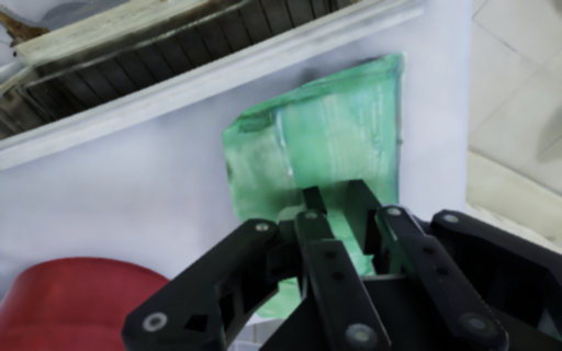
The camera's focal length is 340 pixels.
<question>Measured only along the gripper's pointing direction, how far away from the fingertips is the oven rack seen at [166, 34], in meters? No need to be exact.</question>
<answer>Around 0.13 m forward.</answer>
<question>Sideways, where's the oven rack seen at [166, 34] compared to the fingertips, in meters? No need to be exact.</question>
<answer>0.10 m to the left, approximately.</answer>
<question>In the wrist-mounted camera's picture, how far above or below the tool's aim does the oven rack seen at [166, 34] appear, in meters? No need to be exact.</question>
<answer>Estimate: 0.07 m up.</answer>
